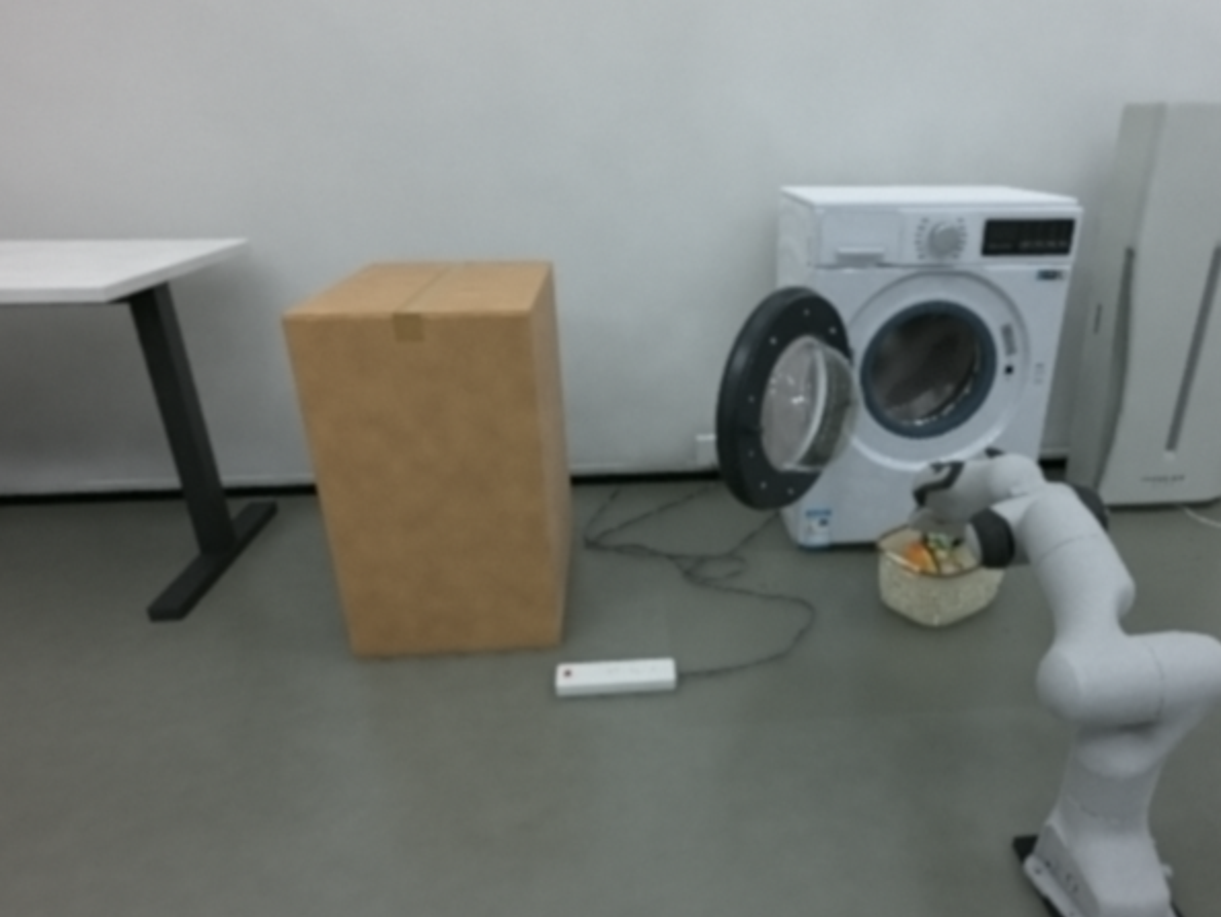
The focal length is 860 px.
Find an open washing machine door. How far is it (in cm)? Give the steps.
Location: (800, 375)
Opposite edges: (789, 286), (789, 505)
Apparent size = 505 - 286 = 219 px
Physical size: about 46.2 cm
Distance = focal length * physical size / apparent size = 860 * 46.2 / 219 = 181.4 cm
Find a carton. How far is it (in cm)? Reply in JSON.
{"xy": [420, 562], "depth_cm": 168.7}
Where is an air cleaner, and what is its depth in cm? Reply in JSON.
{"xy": [1205, 367], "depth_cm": 226.0}
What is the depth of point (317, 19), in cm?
204.0
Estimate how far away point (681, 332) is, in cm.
245.1
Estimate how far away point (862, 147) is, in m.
2.29
